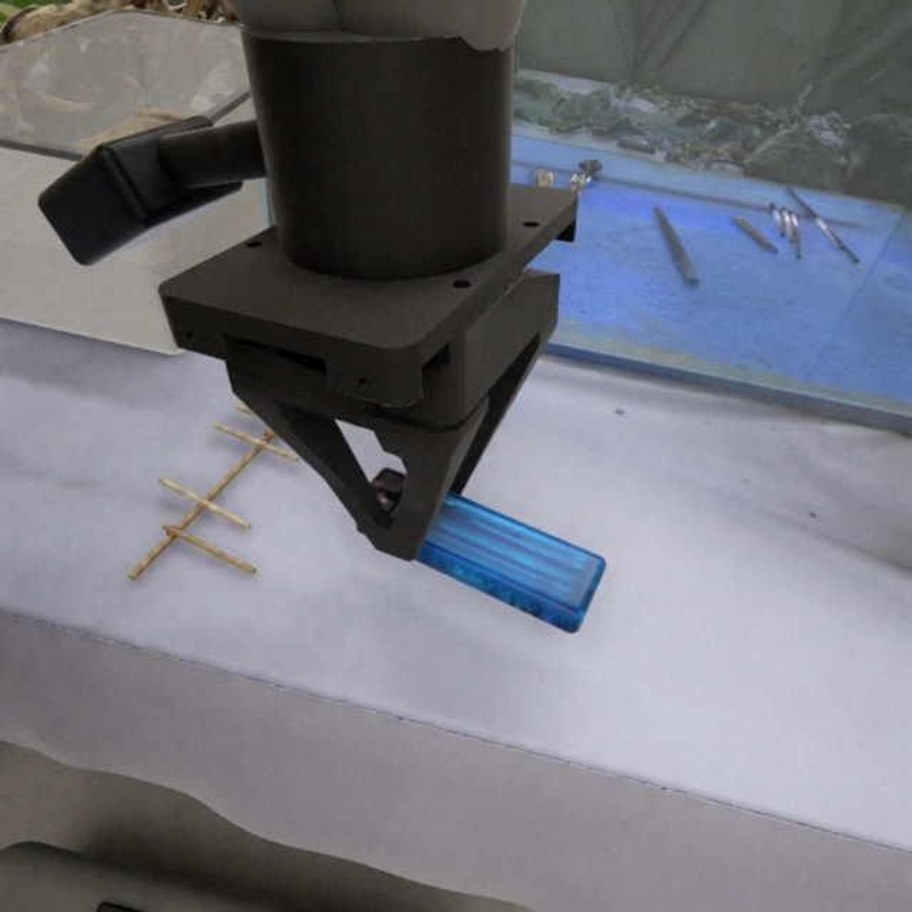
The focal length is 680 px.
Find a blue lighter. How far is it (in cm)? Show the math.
Pixel: (519, 570)
Endpoints: (495, 598), (528, 525)
Apparent span = √((528 − 495)² + (598 − 525)²) = 80 px
Real span ≈ 2.7 cm
Depth = focal length × real span ÷ apparent span = 680 × 2.7 ÷ 80 = 23.0 cm
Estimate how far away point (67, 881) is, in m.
0.63
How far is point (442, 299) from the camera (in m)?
0.14
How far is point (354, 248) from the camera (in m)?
0.14
